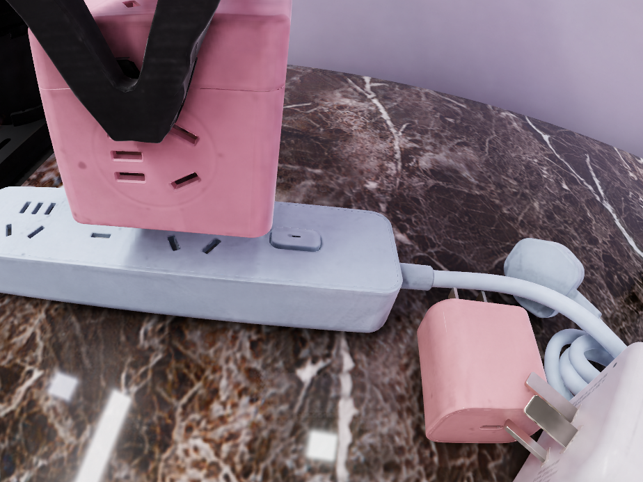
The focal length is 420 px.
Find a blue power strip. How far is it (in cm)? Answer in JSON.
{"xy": [20, 241], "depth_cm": 14.4}
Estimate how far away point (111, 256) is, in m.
0.141
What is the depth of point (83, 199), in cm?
10.8
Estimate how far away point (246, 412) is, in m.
0.134
